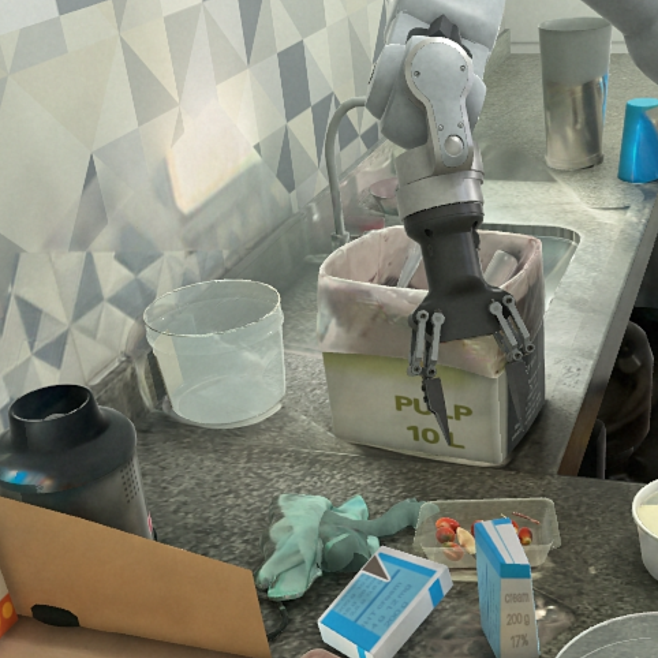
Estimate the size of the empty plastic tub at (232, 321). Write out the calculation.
Physical span: about 16.6 cm
Edges: (157, 364), (282, 339)
Apparent span = sqrt((282 - 157)^2 + (364 - 339)^2) = 127 px
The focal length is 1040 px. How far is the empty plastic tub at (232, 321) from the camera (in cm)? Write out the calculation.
Distance from the camera = focal length * physical span / apparent span = 1040 * 16.6 / 127 = 135.9 cm
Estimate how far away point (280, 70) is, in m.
1.752
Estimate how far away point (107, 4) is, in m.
1.273
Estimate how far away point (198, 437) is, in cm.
135.5
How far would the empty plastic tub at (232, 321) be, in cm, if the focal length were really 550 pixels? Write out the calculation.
Distance from the camera = focal length * physical span / apparent span = 550 * 16.6 / 127 = 71.9 cm
